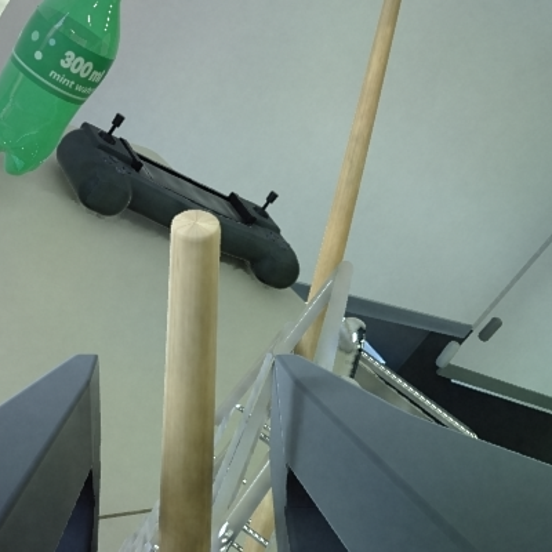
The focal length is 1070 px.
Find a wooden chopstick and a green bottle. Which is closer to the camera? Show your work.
Wooden chopstick: at (185, 352), depth ~ 9.4 cm
Green bottle: at (48, 58), depth ~ 67.4 cm
Depths: 9.4 < 67.4
Closer: wooden chopstick
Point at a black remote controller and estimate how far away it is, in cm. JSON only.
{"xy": [108, 188], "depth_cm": 73.5}
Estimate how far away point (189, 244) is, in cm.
8.7
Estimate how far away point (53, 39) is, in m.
0.67
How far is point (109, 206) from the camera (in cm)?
74.2
